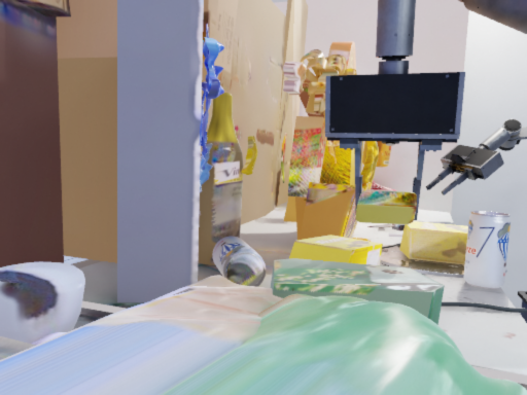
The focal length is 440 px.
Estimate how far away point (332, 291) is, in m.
0.402
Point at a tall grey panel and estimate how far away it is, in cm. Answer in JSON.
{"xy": [155, 59], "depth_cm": 49.7}
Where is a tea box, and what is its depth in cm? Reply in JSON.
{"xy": [377, 210], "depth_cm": 51.9}
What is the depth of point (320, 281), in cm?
42.9
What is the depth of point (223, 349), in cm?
23.2
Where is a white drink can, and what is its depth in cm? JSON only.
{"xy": [485, 223], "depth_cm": 66.1}
